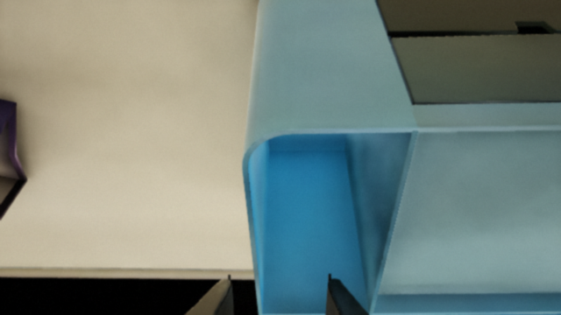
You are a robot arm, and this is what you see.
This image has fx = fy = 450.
Query: Fingertips to the surface at (x=8, y=189), what's the distance? Tell me briefly.
Result: About 18.6 cm.
Query: Follow the gripper's pointing line: does it get within 2 cm of the surface at (x=391, y=277)? Answer yes or no.
Result: no
Query: does the gripper need to shift right to line up with the surface at (x=526, y=290)
Answer yes or no.
Result: yes
Query: Project the fingertip-to-surface at (x=391, y=277) vector onto the approach axis: how long is it? Tell me briefly.
Result: Estimated 1.2 cm.
